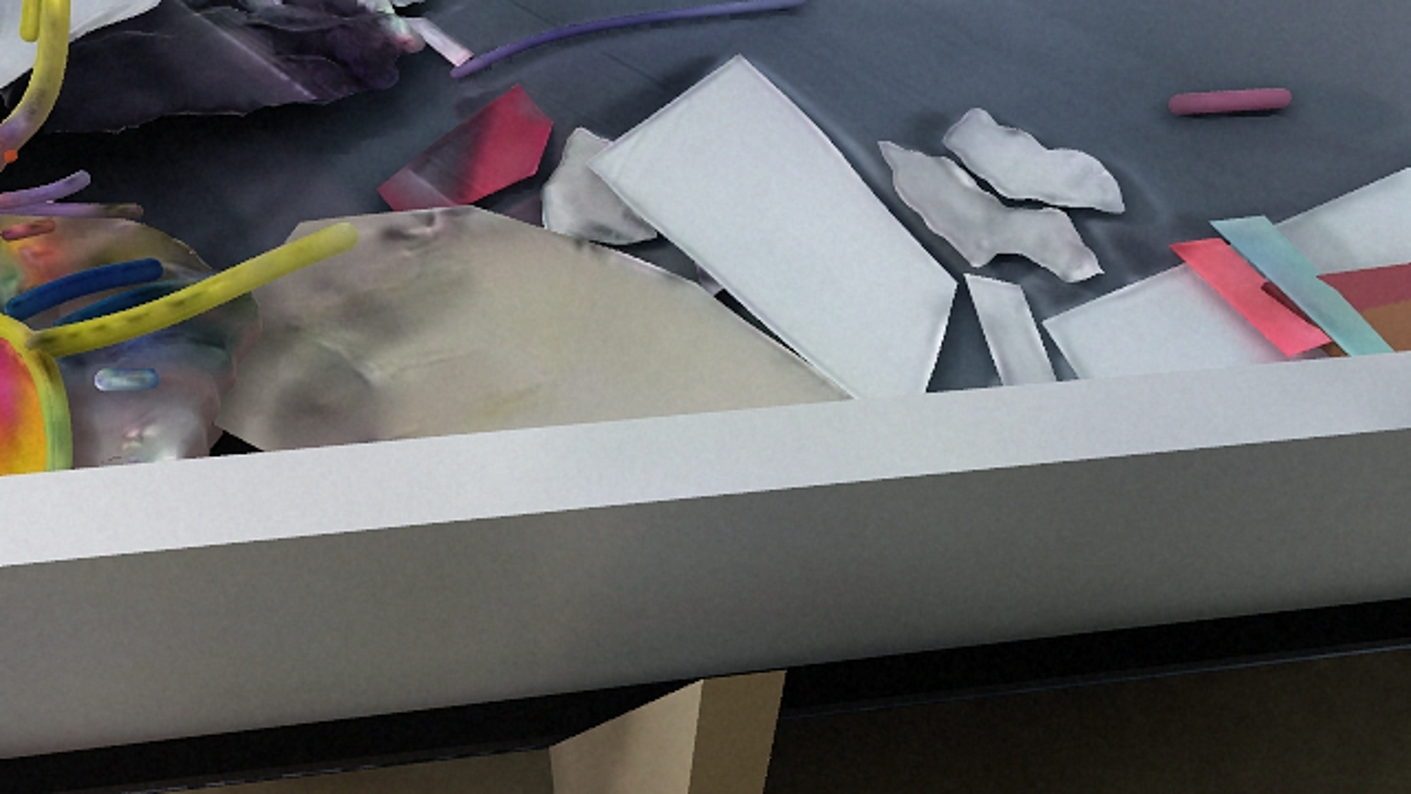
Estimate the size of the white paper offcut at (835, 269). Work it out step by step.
Real span ≈ 18.2 cm
Opposite edges: (661, 108), (935, 361)
Span in the image = √((935 - 661)² + (361 - 108)²) = 373 px
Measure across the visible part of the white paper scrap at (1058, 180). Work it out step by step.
Real span ≈ 9.4 cm
Opposite edges: (946, 132), (1124, 208)
Span in the image = √((1124 - 946)² + (208 - 132)²) = 194 px
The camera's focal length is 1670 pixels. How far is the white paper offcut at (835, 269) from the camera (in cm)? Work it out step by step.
Depth = focal length · real span / span in the image = 1670 · 18.2 / 373 = 81.5 cm
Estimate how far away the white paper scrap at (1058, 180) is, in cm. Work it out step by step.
Depth = focal length · real span / span in the image = 1670 · 9.4 / 194 = 80.9 cm
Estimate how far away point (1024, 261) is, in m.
0.802
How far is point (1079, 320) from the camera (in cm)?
78.9
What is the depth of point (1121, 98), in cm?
85.5
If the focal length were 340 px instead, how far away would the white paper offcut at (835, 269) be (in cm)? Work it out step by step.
Depth = focal length · real span / span in the image = 340 · 18.2 / 373 = 16.6 cm
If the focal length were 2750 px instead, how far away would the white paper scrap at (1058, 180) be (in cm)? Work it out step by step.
Depth = focal length · real span / span in the image = 2750 · 9.4 / 194 = 133.2 cm
